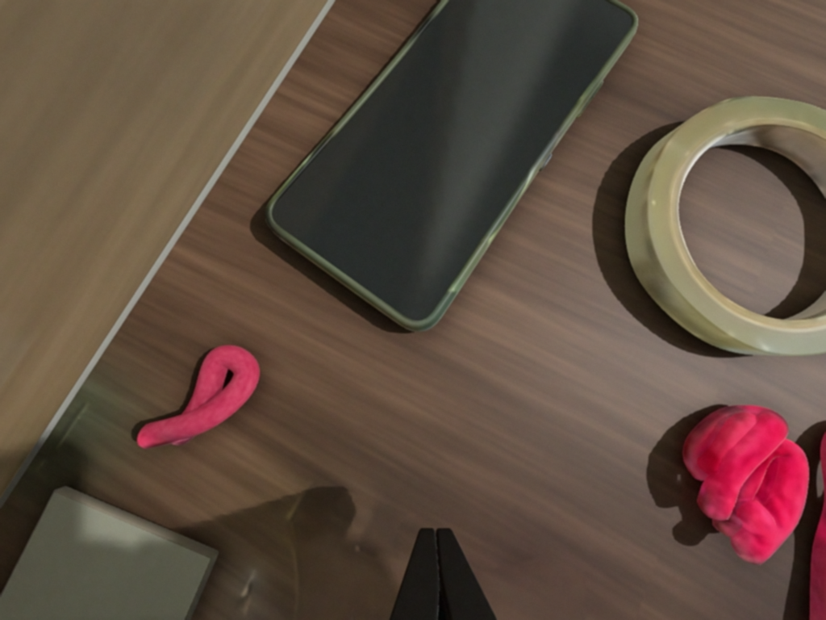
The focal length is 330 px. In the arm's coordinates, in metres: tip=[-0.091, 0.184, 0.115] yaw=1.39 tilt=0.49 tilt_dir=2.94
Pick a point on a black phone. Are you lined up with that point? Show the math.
Black phone: at (463, 139)
Going straight down, the gripper lands at: (427, 494)
Offset right in the picture: about 0.015 m
Offset up in the picture: about 0.133 m
Picture right, in the arm's axes = (cos(yaw), sin(yaw)) = (cos(1.39), sin(1.39)) = (0.180, 0.984)
Picture up, in the arm's axes = (-sin(yaw), cos(yaw)) = (-0.984, 0.180)
Move = offset right * picture right + offset up * picture up = 0.015 * (0.180, 0.984) + 0.133 * (-0.984, 0.180) = (-0.128, 0.039) m
Target = tip + move = (-0.091, 0.184) + (-0.128, 0.039) = (-0.219, 0.223) m
Length of the move = sqrt((-0.128)^2 + 0.039^2) = 0.134 m
Lined up (within 0.02 m)? 0.134 >= 0.02, so no
